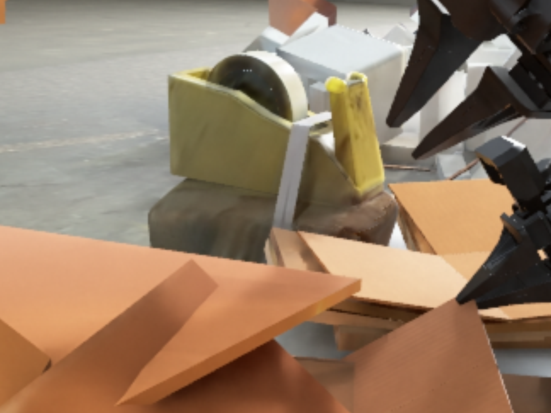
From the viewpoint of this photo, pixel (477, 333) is 600 mm away.
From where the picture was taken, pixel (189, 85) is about 949 mm away.
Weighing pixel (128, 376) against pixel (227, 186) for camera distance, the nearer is pixel (128, 376).
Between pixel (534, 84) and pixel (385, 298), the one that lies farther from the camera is pixel (385, 298).
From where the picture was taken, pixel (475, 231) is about 921 mm away.
